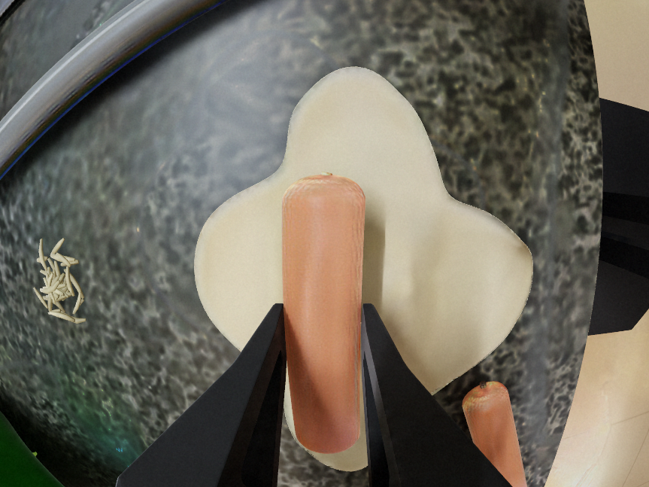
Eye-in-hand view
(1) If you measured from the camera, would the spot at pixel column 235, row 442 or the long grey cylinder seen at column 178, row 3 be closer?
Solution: the spot at pixel column 235, row 442
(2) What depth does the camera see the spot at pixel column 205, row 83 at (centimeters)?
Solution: 14.5 centimeters
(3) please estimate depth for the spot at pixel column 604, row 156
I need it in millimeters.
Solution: 684 millimeters
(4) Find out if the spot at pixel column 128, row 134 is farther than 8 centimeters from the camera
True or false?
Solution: true
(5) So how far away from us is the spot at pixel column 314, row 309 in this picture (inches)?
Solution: 4.2 inches
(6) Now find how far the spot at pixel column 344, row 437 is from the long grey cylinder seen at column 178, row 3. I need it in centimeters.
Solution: 17.9 centimeters
